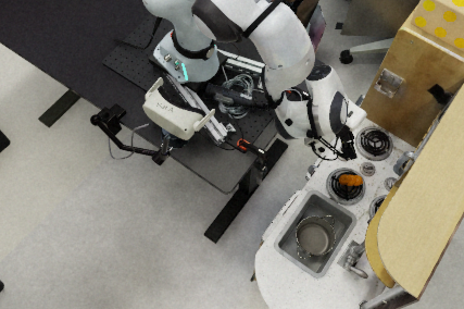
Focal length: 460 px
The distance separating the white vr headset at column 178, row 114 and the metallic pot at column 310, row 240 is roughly 0.62 m.
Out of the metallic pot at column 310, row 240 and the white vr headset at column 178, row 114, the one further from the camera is the metallic pot.
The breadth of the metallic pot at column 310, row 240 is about 0.13 m.
